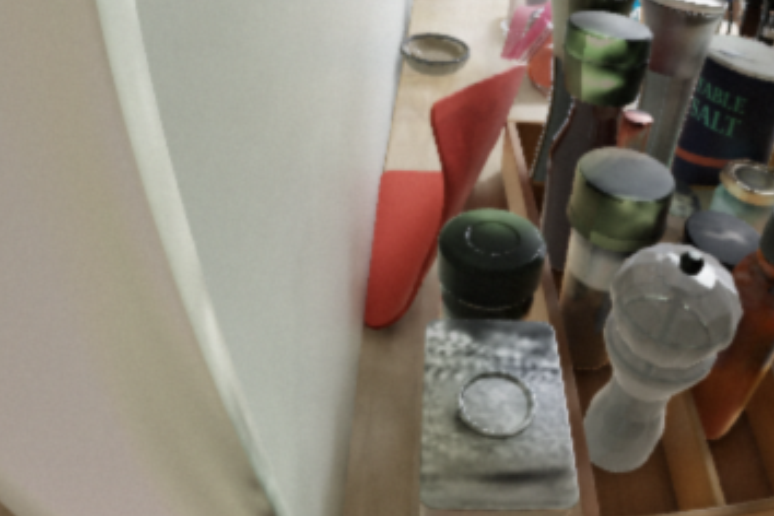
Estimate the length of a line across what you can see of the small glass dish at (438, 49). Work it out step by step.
Real span ≈ 7.9 cm
Opposite edges: (402, 54), (469, 54)
Apparent span = 469 − 402 = 67 px
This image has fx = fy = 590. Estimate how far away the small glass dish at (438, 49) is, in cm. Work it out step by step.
Distance = focal length × real span ÷ apparent span = 590 × 7.9 ÷ 67 = 69.6 cm
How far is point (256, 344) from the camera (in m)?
0.138
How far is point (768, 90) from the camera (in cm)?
37.4
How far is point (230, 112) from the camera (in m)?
0.116
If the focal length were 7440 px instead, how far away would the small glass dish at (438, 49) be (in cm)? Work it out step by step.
Distance = focal length × real span ÷ apparent span = 7440 × 7.9 ÷ 67 = 877.3 cm
